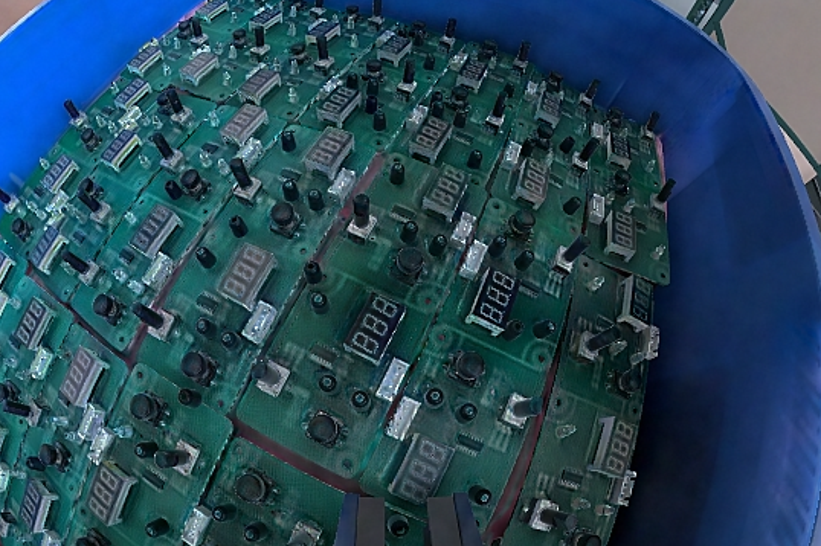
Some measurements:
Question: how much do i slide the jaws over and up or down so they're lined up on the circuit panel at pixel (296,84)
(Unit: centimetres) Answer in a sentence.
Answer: Shift 6 cm left and 15 cm up.

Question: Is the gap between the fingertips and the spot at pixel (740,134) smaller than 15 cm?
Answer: No

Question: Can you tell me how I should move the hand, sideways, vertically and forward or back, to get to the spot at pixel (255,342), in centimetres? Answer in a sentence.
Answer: Move 6 cm left, 3 cm up and 5 cm forward.

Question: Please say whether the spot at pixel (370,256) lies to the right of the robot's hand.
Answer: No

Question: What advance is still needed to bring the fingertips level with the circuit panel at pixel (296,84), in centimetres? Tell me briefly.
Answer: Something like 15 cm.

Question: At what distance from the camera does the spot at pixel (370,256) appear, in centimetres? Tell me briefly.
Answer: Depth: 15 cm.

